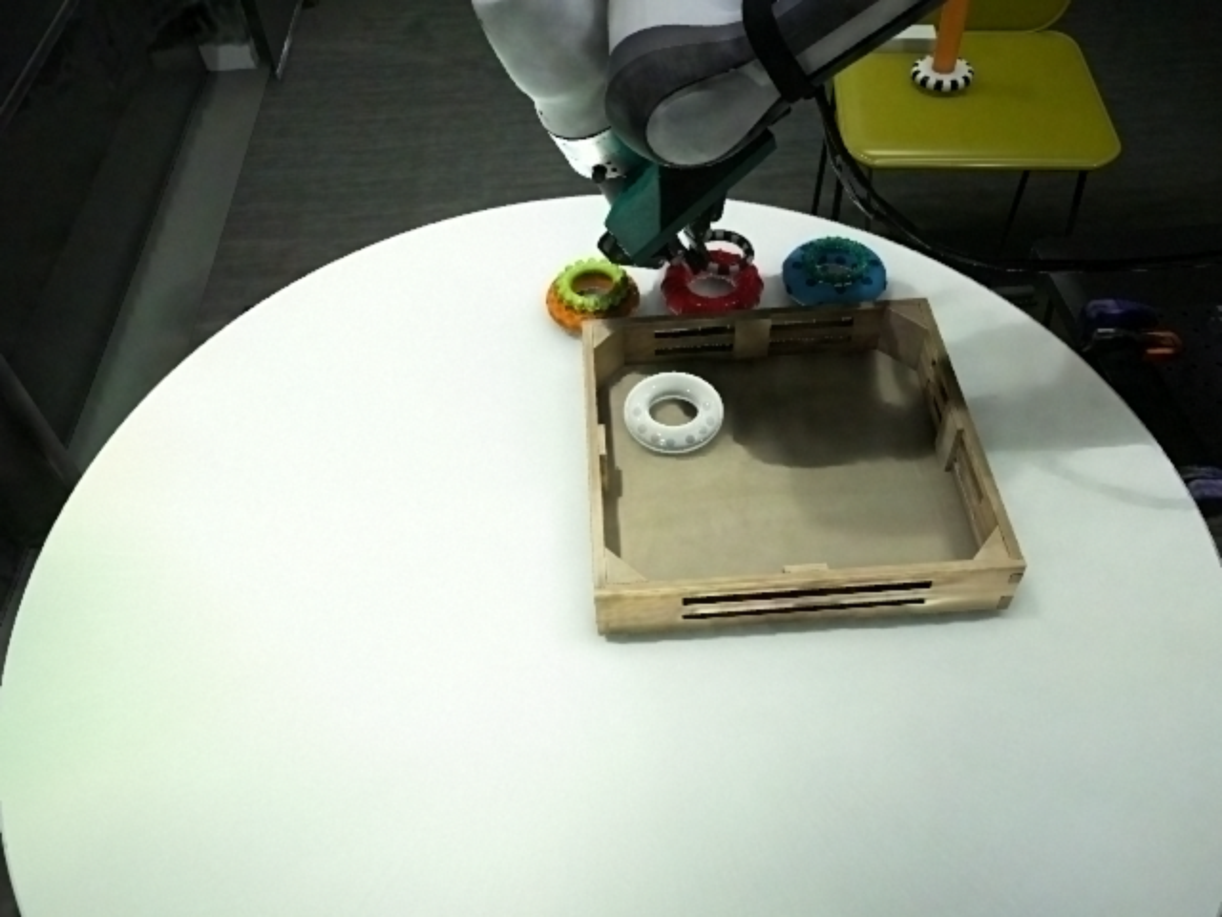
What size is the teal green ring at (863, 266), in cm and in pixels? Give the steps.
True span ≈ 6.3 cm
Opposite edges: (801, 260), (870, 260)
Span in the image = 870 - 801 = 69 px
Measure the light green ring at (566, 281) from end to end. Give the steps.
True span ≈ 6.7 cm
Opposite edges: (556, 284), (628, 284)
Span in the image = 628 - 556 = 72 px
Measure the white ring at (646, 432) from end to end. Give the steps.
True span ≈ 8.2 cm
Opposite edges: (624, 412), (723, 412)
Span in the image = 723 - 624 = 99 px
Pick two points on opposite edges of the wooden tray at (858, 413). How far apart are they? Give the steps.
True span ≈ 30.0 cm
Opposite edges: (588, 478), (983, 451)
Span in the image = sqrt((983 - 588)^2 + (478 - 451)^2) = 396 px
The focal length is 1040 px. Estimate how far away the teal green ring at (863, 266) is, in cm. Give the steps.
Distance from the camera = focal length * true span / span in the image = 1040 * 6.3 / 69 = 95.0 cm
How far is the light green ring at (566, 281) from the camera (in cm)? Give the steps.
Distance from the camera = focal length * true span / span in the image = 1040 * 6.7 / 72 = 96.8 cm
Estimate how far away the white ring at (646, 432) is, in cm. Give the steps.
Distance from the camera = focal length * true span / span in the image = 1040 * 8.2 / 99 = 86.1 cm
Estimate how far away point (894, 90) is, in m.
1.814
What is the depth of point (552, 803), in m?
0.680
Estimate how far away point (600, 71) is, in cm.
70.0
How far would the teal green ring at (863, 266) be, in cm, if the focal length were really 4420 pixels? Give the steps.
Distance from the camera = focal length * true span / span in the image = 4420 * 6.3 / 69 = 403.6 cm
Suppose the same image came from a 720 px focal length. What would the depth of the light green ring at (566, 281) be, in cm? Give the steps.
Distance from the camera = focal length * true span / span in the image = 720 * 6.7 / 72 = 67.0 cm
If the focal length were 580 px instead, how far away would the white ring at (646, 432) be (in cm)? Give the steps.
Distance from the camera = focal length * true span / span in the image = 580 * 8.2 / 99 = 48.0 cm
